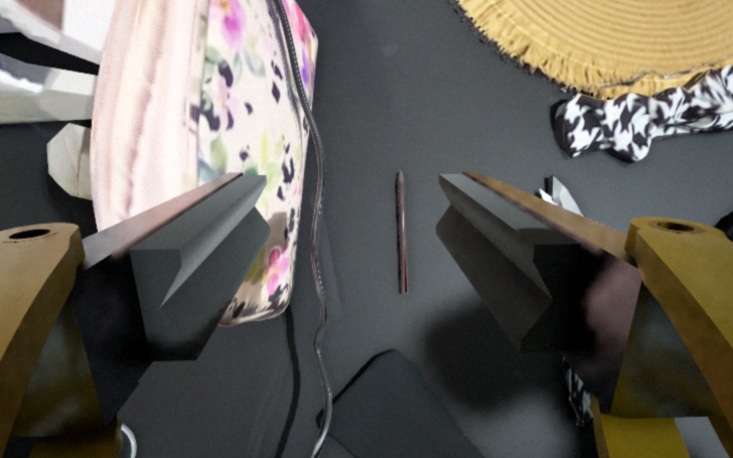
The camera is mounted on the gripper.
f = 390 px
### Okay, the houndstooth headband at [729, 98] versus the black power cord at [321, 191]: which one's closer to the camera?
It's the black power cord.

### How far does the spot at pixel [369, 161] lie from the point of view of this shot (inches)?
The camera is 11.8 in from the spot at pixel [369, 161].

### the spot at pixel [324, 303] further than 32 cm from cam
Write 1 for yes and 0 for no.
0

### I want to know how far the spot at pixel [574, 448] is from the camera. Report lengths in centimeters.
About 28.1 cm from the camera.

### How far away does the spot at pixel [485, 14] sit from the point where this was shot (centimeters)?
Estimated at 31.8 cm.

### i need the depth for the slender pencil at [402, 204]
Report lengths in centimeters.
Estimated at 29.3 cm.

